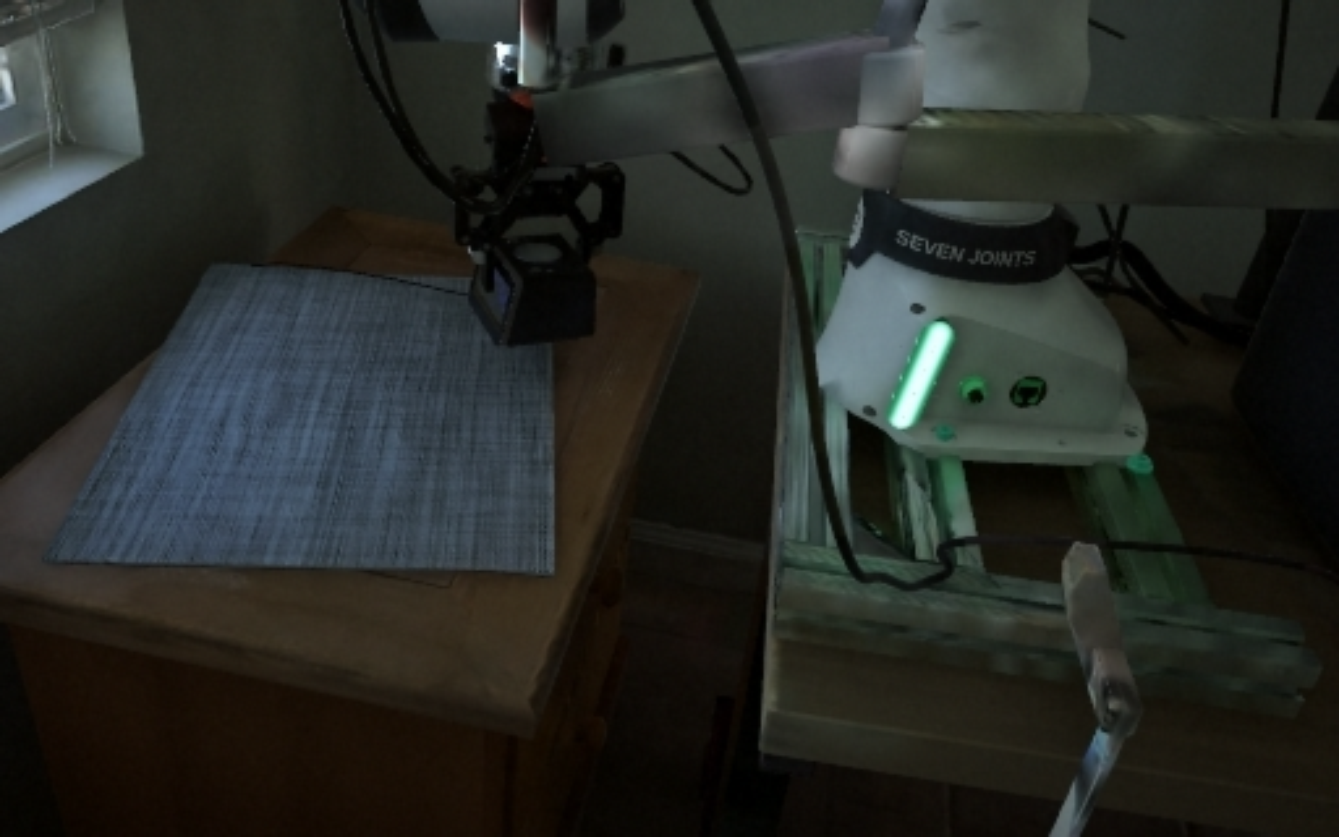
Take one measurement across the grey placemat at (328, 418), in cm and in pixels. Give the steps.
Actual span ≈ 33.2 cm
Edges: (122, 413), (554, 425)
Apparent span = √((554 − 122)² + (425 − 413)²) = 432 px
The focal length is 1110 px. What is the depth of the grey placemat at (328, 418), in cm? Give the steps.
Depth = focal length × actual span / apparent span = 1110 × 33.2 / 432 = 85.3 cm
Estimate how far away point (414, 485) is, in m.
0.828
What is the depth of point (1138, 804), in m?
0.552
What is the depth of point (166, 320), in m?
1.098
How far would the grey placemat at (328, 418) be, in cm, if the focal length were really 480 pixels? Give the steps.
Depth = focal length × actual span / apparent span = 480 × 33.2 / 432 = 36.9 cm
